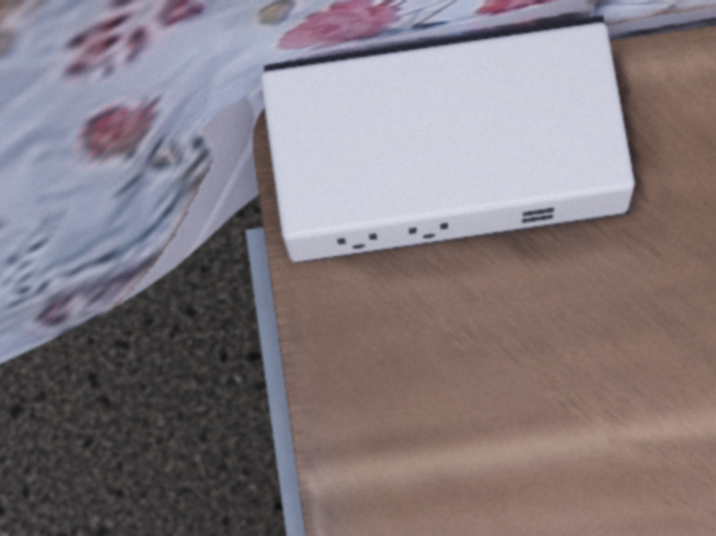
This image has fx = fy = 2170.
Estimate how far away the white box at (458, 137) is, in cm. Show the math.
True span ≈ 14.1 cm
Edges: (272, 165), (621, 113)
Apparent span = √((621 - 272)² + (165 - 113)²) = 353 px
Distance from the camera = focal length × true span / apparent span = 2170 × 14.1 / 353 = 86.7 cm
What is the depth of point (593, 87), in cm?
87.0
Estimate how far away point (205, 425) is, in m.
1.753
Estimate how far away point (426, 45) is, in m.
0.876
